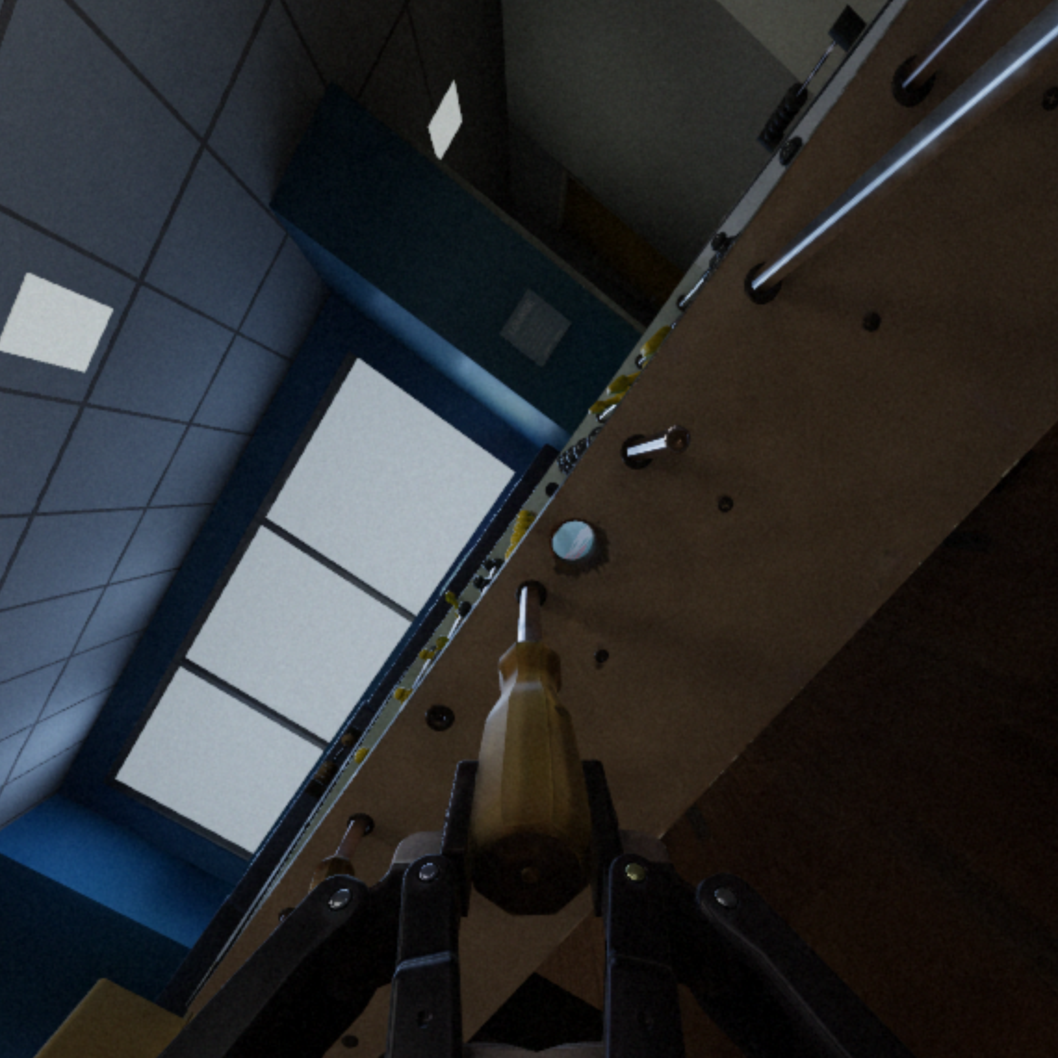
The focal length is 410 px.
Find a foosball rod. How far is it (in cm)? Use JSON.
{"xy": [533, 871], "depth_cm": 10.7}
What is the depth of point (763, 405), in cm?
33.0
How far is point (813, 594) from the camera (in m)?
0.36
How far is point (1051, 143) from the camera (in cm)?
29.0
